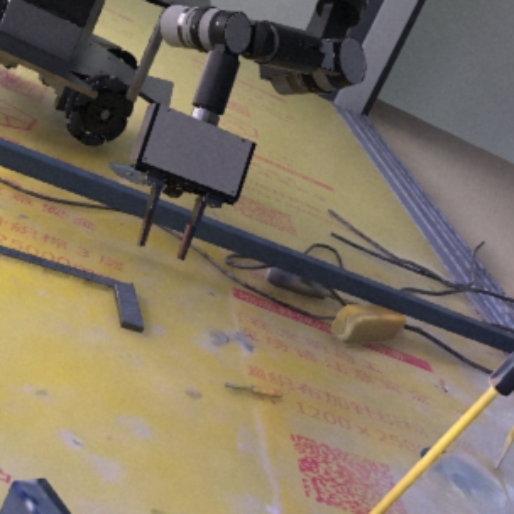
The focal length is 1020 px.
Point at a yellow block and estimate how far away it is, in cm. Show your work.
Position in the image: (366, 318)
Opposite edges: (368, 304), (368, 343)
Apparent span = 343 - 304 = 39 px
Physical span ≈ 6.5 cm
Depth = focal length * physical span / apparent span = 1020 * 6.5 / 39 = 170.0 cm
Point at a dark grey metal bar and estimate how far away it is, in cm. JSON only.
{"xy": [372, 295], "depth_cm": 168.2}
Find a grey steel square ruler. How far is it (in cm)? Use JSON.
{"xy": [122, 298], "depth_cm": 136.3}
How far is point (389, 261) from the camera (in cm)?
223.0
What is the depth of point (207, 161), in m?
1.31
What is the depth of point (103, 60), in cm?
202.6
